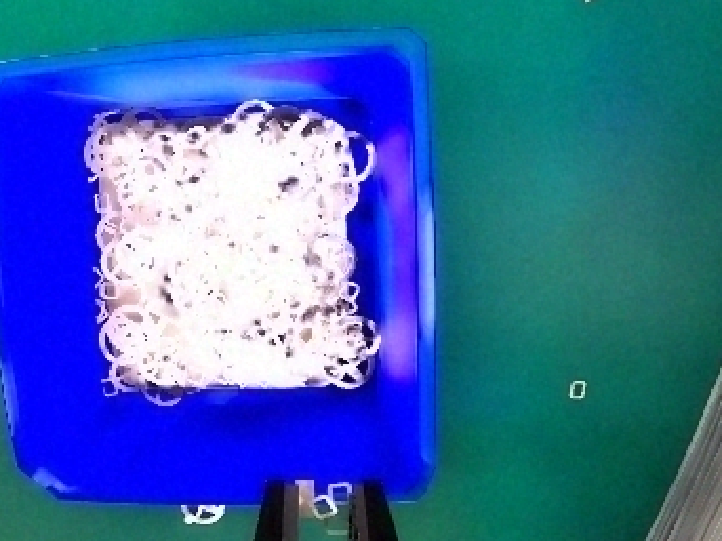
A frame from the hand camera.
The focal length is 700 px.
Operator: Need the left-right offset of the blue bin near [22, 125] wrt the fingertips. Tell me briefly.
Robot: 8.4cm to the left, more or less.
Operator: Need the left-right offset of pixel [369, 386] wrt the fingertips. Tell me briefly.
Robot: 1.7cm to the right, more or less.
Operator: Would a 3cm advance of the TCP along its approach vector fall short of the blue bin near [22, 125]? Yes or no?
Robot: yes
